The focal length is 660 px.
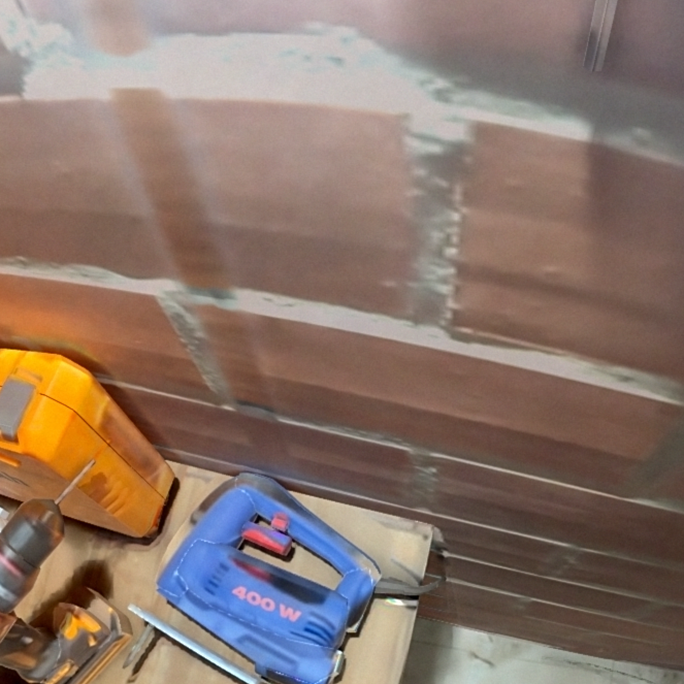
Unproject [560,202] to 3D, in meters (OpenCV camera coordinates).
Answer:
(0.079, -0.053, 0.229)

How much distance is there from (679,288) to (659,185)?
5.7 centimetres

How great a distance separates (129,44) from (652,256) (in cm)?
20.9

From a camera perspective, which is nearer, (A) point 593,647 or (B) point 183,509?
(B) point 183,509

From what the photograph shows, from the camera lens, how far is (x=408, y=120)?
0.219 meters

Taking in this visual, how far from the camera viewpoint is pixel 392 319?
33.3 centimetres

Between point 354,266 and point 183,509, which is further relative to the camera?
point 183,509

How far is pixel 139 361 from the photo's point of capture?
1.561 feet

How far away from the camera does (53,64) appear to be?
0.760 feet

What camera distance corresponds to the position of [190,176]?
0.277m

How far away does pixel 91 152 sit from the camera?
0.276 m

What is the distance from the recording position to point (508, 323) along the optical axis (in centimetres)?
30.6

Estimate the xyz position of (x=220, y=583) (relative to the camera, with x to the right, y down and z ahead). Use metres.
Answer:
(-0.112, 0.216, 0.561)

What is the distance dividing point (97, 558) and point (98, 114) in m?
0.536

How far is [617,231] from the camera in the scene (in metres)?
0.231

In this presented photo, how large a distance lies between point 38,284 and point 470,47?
328mm

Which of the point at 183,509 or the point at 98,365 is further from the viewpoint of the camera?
the point at 183,509
